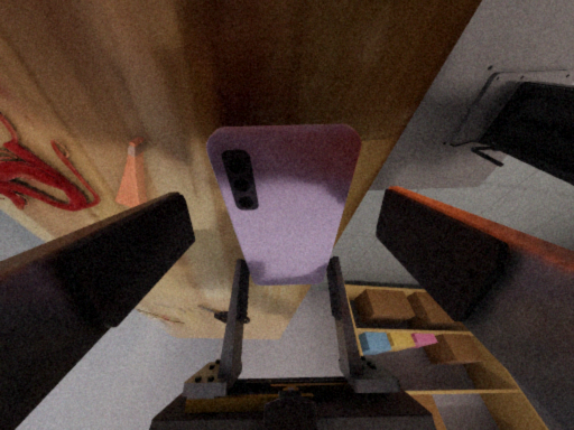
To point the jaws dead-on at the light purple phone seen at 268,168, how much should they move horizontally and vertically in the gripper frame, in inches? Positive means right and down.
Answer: [-0.3, -0.8]
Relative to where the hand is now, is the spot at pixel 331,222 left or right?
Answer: right
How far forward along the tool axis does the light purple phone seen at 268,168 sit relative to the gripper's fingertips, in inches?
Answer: 0.5
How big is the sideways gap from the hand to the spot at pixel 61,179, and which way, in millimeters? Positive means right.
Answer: -203
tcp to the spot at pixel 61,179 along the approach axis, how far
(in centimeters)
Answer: 8.2
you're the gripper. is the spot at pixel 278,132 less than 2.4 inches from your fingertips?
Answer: yep
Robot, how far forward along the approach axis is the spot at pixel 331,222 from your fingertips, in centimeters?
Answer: 2.6
